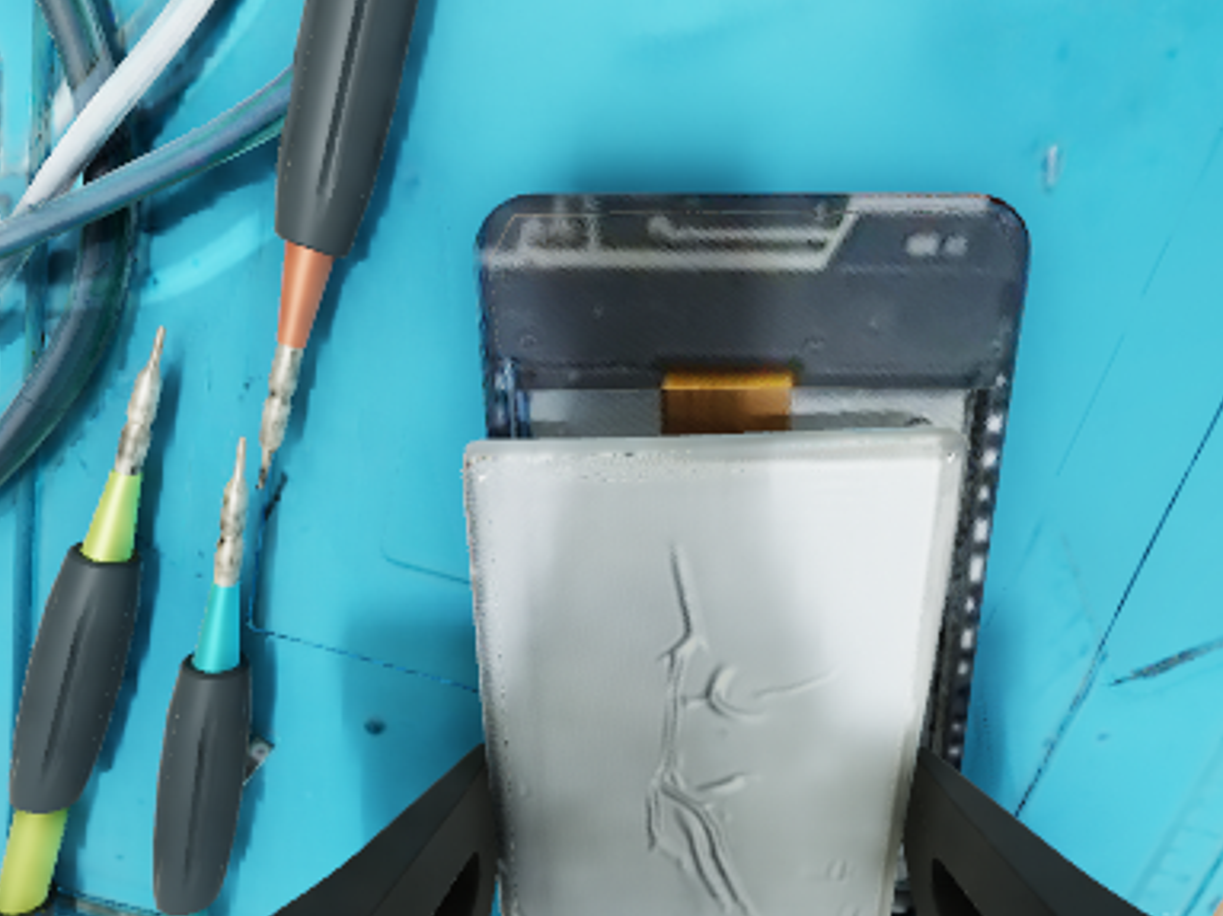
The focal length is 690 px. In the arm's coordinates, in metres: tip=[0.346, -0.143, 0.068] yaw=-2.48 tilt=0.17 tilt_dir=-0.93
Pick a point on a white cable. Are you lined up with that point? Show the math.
White cable: at (138, 65)
Spot straight below the gripper: (698, 741)
Offset right in the picture ≈ -0.069 m
Offset up in the picture ≈ 0.100 m
Picture right, in the arm's axes = (cos(yaw), sin(yaw)) = (cos(-2.48), sin(-2.48)) = (-0.789, -0.614)
Picture up, in the arm's axes = (-sin(yaw), cos(yaw)) = (0.614, -0.789)
Move = offset right × picture right + offset up × picture up = -0.069 × (-0.789, -0.614) + 0.100 × (0.614, -0.789) = (0.116, -0.037) m
Target = tip + move = (0.346, -0.143) + (0.116, -0.037) = (0.462, -0.180) m
Distance to move = √(0.116² + (-0.037)²) = 0.122 m
Lined up (within 0.02 m)? 0.122 ≥ 0.02, so no
